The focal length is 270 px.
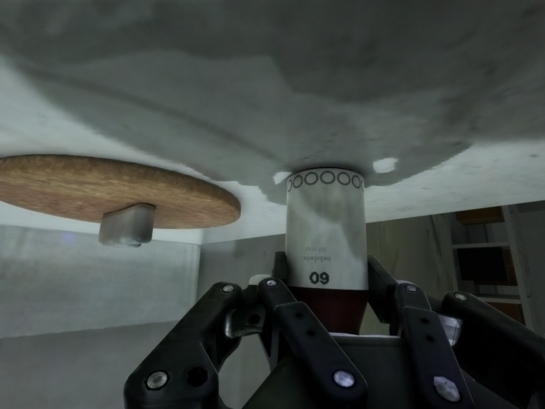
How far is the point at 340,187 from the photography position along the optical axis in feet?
0.49

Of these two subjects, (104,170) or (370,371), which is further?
(104,170)

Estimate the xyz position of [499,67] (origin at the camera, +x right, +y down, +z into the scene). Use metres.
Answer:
(0.068, -0.041, 0.080)

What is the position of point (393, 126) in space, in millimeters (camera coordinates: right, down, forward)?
(51, -33, 113)

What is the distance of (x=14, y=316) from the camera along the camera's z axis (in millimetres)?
373

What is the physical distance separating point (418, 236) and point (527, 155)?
1.59 meters

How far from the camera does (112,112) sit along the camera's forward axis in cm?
10.7

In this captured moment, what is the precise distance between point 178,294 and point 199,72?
528 mm

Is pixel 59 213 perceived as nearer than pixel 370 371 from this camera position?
No

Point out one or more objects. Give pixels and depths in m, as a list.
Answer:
- brown round trivet [91,199]: 0.196 m
- grey block [115,231]: 0.218 m

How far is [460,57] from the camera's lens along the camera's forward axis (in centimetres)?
7.7

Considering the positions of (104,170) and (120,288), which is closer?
(104,170)

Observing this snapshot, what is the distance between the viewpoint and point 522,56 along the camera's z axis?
0.08 m

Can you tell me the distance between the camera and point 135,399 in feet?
0.22

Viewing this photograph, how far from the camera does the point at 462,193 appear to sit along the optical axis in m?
0.20

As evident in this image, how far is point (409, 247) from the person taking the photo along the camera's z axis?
141.3 centimetres

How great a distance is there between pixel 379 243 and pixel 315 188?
44.94 inches

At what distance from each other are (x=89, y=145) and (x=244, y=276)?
1.894ft
